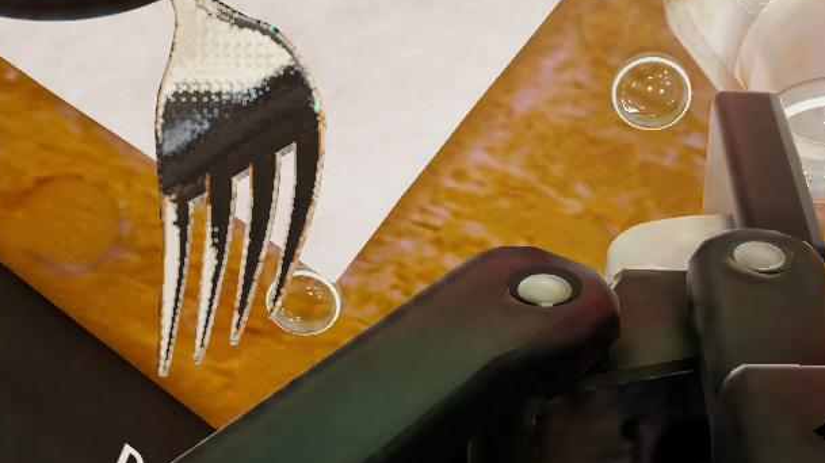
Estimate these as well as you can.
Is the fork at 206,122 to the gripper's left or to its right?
left

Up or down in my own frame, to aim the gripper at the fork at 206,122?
down

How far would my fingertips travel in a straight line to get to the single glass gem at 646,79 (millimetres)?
approx. 153 mm

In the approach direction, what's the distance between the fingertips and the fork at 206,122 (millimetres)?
approx. 36 mm

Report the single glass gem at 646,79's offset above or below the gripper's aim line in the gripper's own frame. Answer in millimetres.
down: 50 mm

